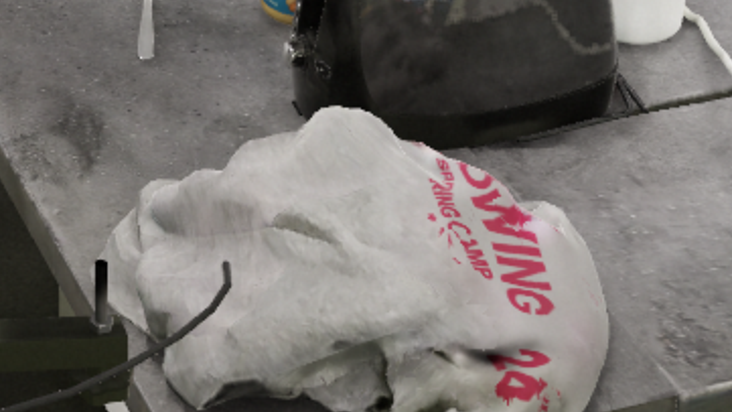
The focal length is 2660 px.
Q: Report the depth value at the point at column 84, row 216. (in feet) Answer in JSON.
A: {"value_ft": 6.9}
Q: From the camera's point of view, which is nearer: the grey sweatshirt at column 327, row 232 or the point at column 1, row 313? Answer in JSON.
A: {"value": "grey sweatshirt at column 327, row 232"}
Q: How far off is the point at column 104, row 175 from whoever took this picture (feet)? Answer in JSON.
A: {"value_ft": 7.1}
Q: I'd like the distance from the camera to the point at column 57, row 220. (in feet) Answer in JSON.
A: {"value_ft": 6.9}
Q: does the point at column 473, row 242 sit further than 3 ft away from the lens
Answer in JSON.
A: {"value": true}
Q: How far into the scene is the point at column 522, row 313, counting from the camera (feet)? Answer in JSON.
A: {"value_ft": 6.3}
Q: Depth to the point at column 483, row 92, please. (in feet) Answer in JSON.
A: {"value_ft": 7.2}
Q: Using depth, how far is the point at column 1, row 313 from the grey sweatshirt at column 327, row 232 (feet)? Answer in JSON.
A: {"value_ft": 5.9}
